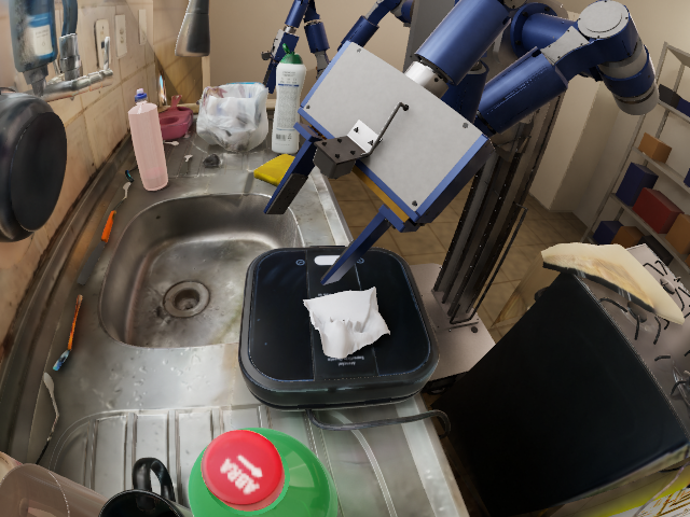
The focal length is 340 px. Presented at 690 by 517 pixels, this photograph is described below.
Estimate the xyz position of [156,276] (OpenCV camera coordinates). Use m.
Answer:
(-0.373, 0.035, 0.602)

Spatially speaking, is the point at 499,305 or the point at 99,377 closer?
the point at 99,377

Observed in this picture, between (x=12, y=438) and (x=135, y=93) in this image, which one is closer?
(x=12, y=438)

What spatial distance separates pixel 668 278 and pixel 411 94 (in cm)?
99.4

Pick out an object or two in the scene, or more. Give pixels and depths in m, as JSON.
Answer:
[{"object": "white paper towel", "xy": [349, 327], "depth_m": 0.320}, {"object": "faucet", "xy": [69, 43], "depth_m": 0.257}, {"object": "white cleaner bottle", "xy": [286, 110], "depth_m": 0.752}, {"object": "white trash bag", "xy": [243, 111], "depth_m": 0.738}]

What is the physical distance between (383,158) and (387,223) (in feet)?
0.182

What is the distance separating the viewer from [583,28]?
26.0 cm

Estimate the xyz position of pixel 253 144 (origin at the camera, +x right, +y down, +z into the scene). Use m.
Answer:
(-0.233, -0.291, 0.816)

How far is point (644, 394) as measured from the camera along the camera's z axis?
1.409 ft

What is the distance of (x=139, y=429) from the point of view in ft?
0.970

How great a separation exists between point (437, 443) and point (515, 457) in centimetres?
68.4

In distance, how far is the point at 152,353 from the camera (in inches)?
14.49

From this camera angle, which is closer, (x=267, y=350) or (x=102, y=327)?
(x=267, y=350)

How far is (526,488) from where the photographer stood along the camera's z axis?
28.24 inches

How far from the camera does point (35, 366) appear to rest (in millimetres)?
300

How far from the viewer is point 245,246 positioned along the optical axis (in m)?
0.700

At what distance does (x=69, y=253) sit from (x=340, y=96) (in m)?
0.517

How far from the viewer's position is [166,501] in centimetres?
17.8
